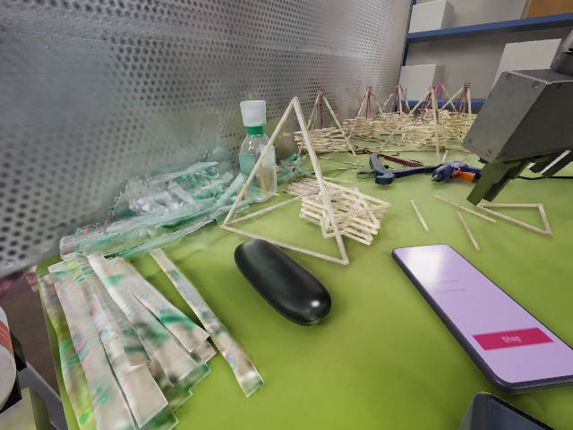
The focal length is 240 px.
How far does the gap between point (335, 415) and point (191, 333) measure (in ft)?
0.406

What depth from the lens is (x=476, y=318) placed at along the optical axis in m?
0.204

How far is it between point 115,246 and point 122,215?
0.044 meters

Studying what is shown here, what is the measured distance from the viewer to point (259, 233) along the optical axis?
1.151 feet

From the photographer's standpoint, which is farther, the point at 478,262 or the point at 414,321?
the point at 478,262

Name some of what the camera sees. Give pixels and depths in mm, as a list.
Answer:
- empty wrappers (141, 212): 349 mm
- flat whitish strips (145, 403): 160 mm
- black glasses case (268, 277): 232 mm
- smartphone (492, 322): 200 mm
- wooden stick structure (436, 137): 562 mm

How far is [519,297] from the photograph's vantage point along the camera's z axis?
0.234 m

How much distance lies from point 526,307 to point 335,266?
0.175 meters

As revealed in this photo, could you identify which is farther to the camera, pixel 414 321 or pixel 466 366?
pixel 414 321

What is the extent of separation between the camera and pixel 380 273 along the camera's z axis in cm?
27.1

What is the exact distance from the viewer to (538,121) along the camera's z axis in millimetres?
250

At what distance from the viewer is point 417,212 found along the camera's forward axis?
381mm

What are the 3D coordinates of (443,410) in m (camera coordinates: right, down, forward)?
(0.101, 0.126, 0.158)

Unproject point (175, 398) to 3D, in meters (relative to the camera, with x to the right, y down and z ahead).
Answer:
(-0.076, 0.126, 0.168)

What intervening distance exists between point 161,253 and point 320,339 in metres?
0.220

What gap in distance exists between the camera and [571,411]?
0.153m

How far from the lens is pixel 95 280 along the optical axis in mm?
259

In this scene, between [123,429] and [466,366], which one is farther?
[466,366]
